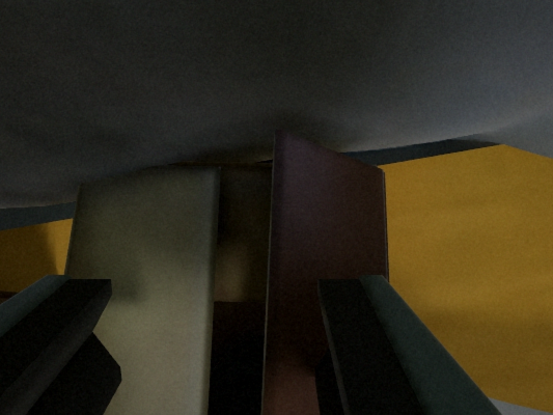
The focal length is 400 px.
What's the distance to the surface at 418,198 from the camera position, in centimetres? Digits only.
20.3

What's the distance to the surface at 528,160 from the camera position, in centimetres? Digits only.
20.6

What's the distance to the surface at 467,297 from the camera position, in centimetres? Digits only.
18.9

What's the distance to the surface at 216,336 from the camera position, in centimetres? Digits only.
18.6

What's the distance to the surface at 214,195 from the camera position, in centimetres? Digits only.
10.7

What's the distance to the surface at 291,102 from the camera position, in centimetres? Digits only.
8.7

